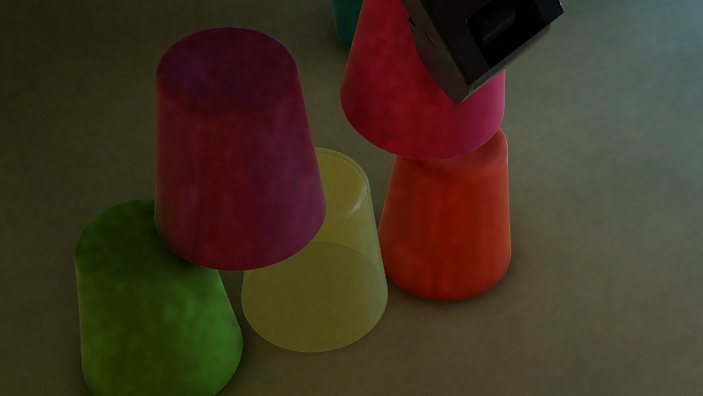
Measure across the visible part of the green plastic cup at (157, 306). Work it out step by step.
True size ≈ 6.6 cm
Opposite edges: (78, 312), (229, 302)
Size in the image = √((229 − 78)² + (312 − 302)²) = 151 px
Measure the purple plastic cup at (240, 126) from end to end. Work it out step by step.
True size ≈ 10.2 cm
Opposite edges: (240, 26), (240, 270)
Size in the image = 270 − 26 = 244 px
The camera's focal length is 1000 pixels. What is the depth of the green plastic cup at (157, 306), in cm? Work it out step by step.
Depth = focal length × true size / size in the image = 1000 × 6.6 / 151 = 43.7 cm
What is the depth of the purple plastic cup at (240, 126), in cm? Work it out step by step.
Depth = focal length × true size / size in the image = 1000 × 10.2 / 244 = 41.8 cm
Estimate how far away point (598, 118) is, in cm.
65.2
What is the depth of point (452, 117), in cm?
42.6
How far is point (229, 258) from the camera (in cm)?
42.4
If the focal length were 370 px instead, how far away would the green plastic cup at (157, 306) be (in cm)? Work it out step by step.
Depth = focal length × true size / size in the image = 370 × 6.6 / 151 = 16.2 cm
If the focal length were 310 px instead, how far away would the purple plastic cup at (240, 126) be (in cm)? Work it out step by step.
Depth = focal length × true size / size in the image = 310 × 10.2 / 244 = 13.0 cm
